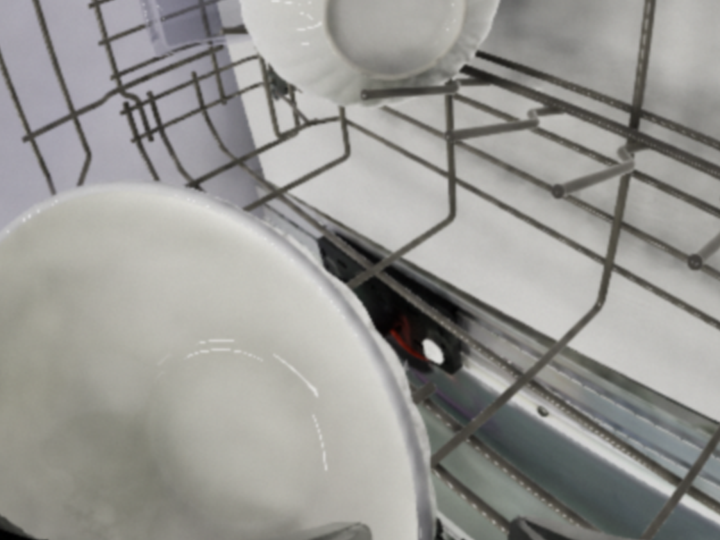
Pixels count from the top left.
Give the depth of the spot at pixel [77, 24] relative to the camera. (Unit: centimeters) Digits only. 52.8
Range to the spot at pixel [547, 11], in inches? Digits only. 9.6
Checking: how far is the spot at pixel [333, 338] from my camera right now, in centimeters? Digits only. 13.2
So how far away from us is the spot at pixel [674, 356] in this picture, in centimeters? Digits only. 28.9
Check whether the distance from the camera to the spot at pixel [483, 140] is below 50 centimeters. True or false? True
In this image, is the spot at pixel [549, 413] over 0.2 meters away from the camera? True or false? True
